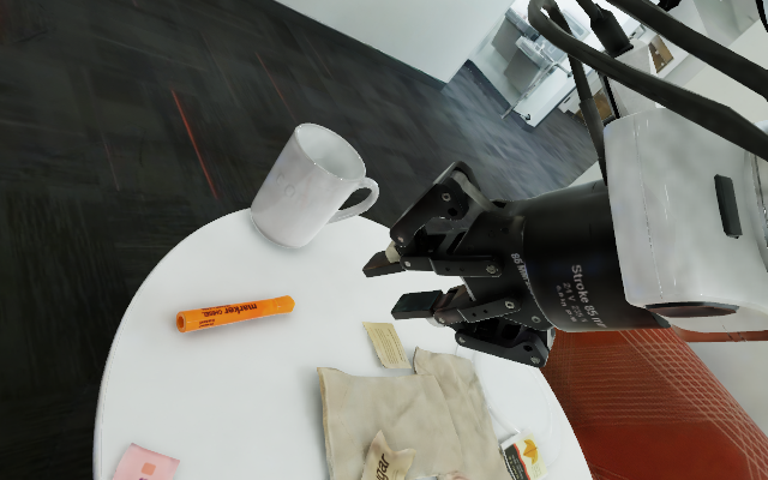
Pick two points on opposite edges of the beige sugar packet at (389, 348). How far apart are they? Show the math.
True span ~ 6.1 cm
Edges: (377, 322), (398, 368)
Apparent span = sqrt((398 - 377)**2 + (368 - 322)**2) = 51 px
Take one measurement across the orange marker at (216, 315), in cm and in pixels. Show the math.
True span ~ 9.4 cm
Edges: (176, 322), (276, 306)
Apparent span = sqrt((276 - 176)**2 + (322 - 306)**2) = 101 px
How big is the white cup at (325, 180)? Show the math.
True span ~ 14.2 cm
Edges: (286, 247), (348, 143)
Apparent span = sqrt((348 - 286)**2 + (247 - 143)**2) = 121 px
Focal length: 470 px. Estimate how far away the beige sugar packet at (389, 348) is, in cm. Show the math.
Distance = focal length * true span / apparent span = 470 * 6.1 / 51 = 56.2 cm
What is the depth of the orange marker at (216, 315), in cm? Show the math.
Distance = focal length * true span / apparent span = 470 * 9.4 / 101 = 43.7 cm
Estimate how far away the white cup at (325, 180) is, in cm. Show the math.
Distance = focal length * true span / apparent span = 470 * 14.2 / 121 = 55.2 cm
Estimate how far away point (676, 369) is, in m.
1.05
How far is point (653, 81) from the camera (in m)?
0.11
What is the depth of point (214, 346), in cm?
41.4
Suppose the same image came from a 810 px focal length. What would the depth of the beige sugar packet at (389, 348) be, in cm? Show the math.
Distance = focal length * true span / apparent span = 810 * 6.1 / 51 = 96.9 cm
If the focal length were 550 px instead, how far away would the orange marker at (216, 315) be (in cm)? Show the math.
Distance = focal length * true span / apparent span = 550 * 9.4 / 101 = 51.2 cm
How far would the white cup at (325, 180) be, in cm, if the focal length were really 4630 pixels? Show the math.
Distance = focal length * true span / apparent span = 4630 * 14.2 / 121 = 543.4 cm
